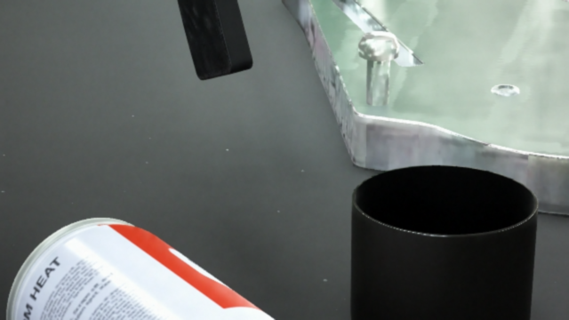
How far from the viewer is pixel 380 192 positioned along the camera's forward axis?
24.75 inches

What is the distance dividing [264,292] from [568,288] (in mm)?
97

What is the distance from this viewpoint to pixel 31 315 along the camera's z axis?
0.58m

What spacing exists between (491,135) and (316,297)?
0.11m

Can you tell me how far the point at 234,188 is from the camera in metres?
0.76

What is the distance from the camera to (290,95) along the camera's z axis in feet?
2.79

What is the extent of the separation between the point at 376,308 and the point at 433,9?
1.003ft

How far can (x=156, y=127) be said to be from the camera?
0.81m

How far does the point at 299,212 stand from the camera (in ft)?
2.42

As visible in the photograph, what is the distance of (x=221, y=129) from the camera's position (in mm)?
813

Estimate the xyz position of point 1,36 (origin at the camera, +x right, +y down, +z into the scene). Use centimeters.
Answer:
(-12.0, -5.3, 91.5)

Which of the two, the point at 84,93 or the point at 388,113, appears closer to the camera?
the point at 388,113

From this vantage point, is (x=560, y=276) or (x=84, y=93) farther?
(x=84, y=93)

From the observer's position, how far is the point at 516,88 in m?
0.79

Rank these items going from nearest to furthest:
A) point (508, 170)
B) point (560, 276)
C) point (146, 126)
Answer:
point (560, 276) < point (508, 170) < point (146, 126)

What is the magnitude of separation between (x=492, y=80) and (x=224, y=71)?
246mm

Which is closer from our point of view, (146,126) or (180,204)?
(180,204)

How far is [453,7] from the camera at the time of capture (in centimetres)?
89.0

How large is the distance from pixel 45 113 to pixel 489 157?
18.3 centimetres

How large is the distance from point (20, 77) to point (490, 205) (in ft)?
0.95

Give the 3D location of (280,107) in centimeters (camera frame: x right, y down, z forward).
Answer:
(-0.2, -2.1, 83.7)

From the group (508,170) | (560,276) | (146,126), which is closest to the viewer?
(560,276)

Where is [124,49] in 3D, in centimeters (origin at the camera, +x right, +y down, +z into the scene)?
(-6.7, -4.6, 90.0)
